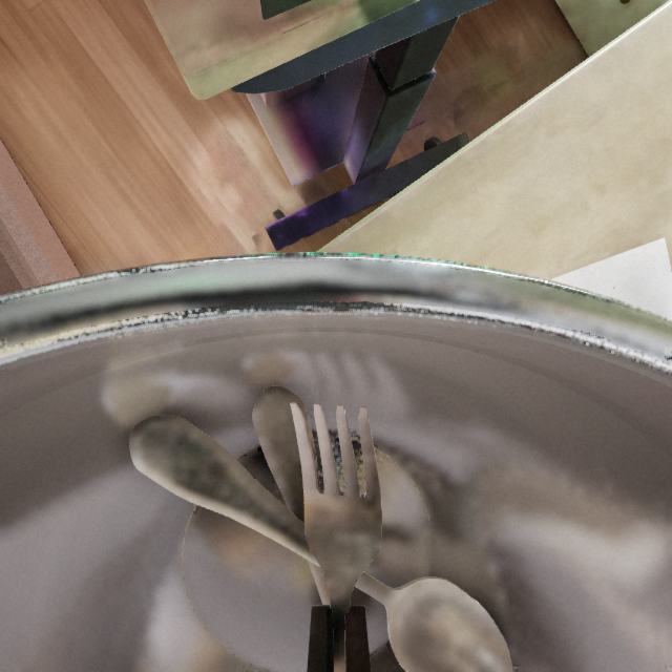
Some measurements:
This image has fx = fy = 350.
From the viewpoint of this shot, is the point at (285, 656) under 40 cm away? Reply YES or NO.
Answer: YES.
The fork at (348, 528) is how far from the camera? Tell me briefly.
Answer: It's roughly 11.6 cm from the lens.
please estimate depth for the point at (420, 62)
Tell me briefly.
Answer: About 53.8 cm from the camera.
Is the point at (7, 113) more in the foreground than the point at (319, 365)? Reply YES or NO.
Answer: NO.
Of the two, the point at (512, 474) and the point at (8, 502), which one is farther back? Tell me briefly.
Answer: the point at (512, 474)
